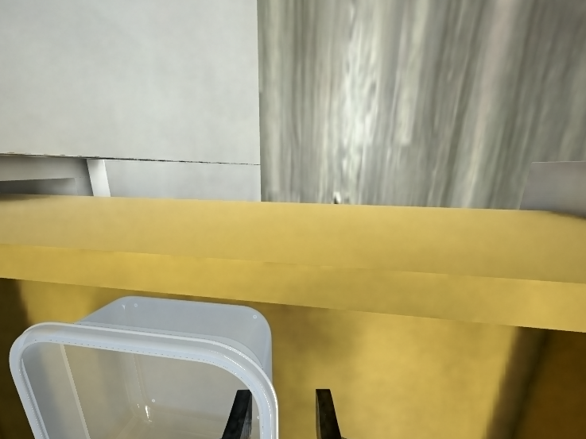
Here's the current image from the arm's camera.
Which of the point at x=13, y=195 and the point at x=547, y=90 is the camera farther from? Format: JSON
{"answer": "point at x=547, y=90"}

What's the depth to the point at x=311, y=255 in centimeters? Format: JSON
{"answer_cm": 6.8}

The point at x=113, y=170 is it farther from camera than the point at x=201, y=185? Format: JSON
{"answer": false}

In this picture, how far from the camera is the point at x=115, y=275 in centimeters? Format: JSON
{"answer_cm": 7.0}

